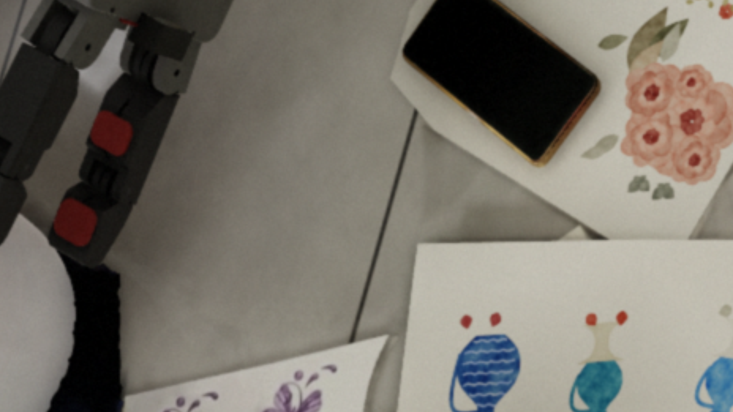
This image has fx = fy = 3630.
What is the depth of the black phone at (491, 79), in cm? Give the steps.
Real size ≈ 7.7 cm
Endpoints: (467, 111), (532, 27)
Apparent size = sqrt((532 - 467)^2 + (111 - 27)^2) = 106 px
Distance from the camera = focal length * real size / apparent size = 3630 * 7.7 / 106 = 263.7 cm
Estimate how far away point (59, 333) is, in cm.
274.7
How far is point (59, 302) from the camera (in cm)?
275.2
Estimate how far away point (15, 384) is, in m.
2.71
